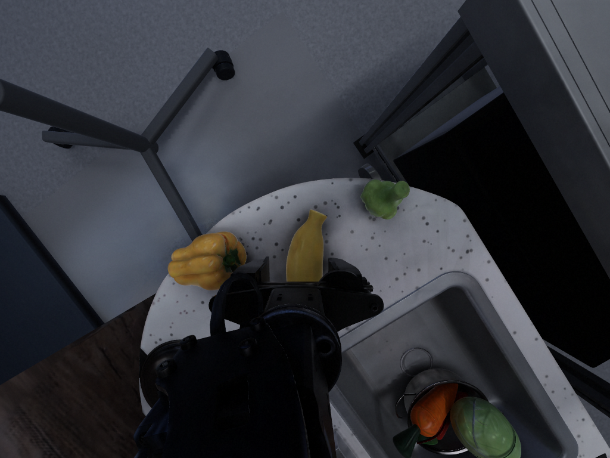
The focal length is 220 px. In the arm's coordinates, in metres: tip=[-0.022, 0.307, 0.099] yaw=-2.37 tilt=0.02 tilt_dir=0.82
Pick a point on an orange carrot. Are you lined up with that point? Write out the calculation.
Orange carrot: at (429, 418)
Spot straight below the gripper: (299, 263)
Offset right in the image ~ 0.142 m
Offset up in the image ~ -0.178 m
Image right, in the arm's axes = (cos(yaw), sin(yaw)) = (cos(-2.37), sin(-2.37)) = (-0.717, -0.697)
Image up, in the arm's axes = (-sin(yaw), cos(yaw)) = (0.697, -0.717)
Move = offset right * image right + offset up * image up = 0.142 * (-0.717, -0.697) + (-0.178) * (0.697, -0.717) = (-0.226, 0.029) m
Goal = tip + move = (-0.022, 0.307) + (-0.226, 0.029) = (-0.248, 0.336) m
Length of the move = sqrt((-0.226)**2 + 0.029**2) = 0.228 m
Lined up (within 0.02 m)? 0.228 >= 0.02, so no
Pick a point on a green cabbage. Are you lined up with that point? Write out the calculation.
Green cabbage: at (470, 424)
Spot straight below the gripper: (299, 263)
Offset right in the image ~ 0.179 m
Offset up in the image ~ -0.174 m
Image right, in the arm's axes = (cos(yaw), sin(yaw)) = (cos(-2.37), sin(-2.37)) = (-0.717, -0.697)
Image up, in the arm's axes = (-sin(yaw), cos(yaw)) = (0.697, -0.717)
Move = offset right * image right + offset up * image up = 0.179 * (-0.717, -0.697) + (-0.174) * (0.697, -0.717) = (-0.250, 0.000) m
Goal = tip + move = (-0.022, 0.307) + (-0.250, 0.000) = (-0.272, 0.307) m
Length of the move = sqrt((-0.250)**2 + 0.000**2) = 0.250 m
Lined up (within 0.02 m)? 0.250 >= 0.02, so no
